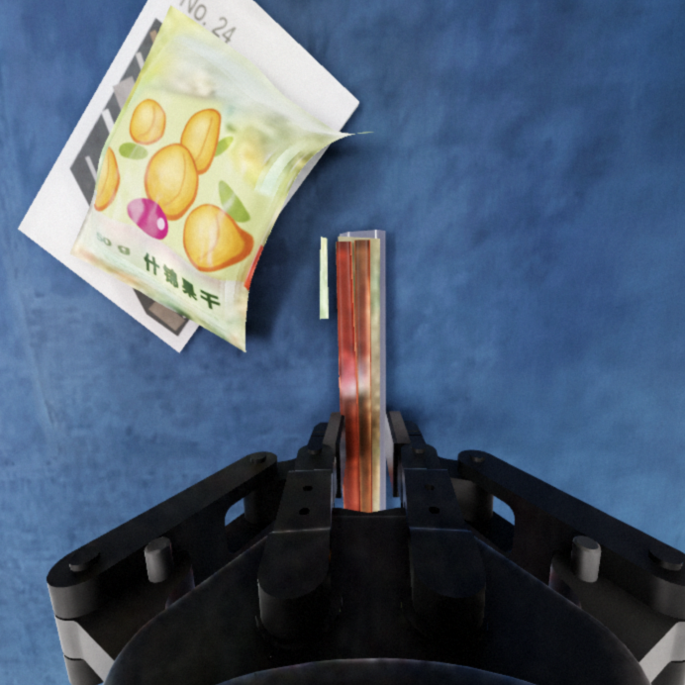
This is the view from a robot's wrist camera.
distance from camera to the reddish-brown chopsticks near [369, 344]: 5.7 in
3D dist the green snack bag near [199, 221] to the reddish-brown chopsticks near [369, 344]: 3.2 in
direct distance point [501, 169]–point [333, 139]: 3.0 in
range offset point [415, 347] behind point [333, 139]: 1.4 in
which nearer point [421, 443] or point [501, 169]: point [421, 443]
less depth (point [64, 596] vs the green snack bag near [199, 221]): point [64, 596]
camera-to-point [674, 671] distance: 2.3 in
